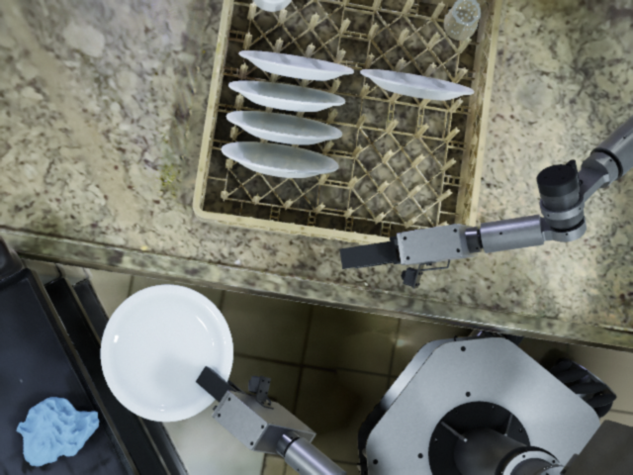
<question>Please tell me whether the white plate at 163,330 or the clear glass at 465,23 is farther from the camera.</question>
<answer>clear glass</answer>
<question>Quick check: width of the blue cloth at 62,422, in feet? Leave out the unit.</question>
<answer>0.4</answer>
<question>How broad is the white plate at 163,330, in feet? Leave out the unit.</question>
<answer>0.7</answer>
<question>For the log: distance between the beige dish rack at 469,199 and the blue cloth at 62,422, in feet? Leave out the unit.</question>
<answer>2.7</answer>
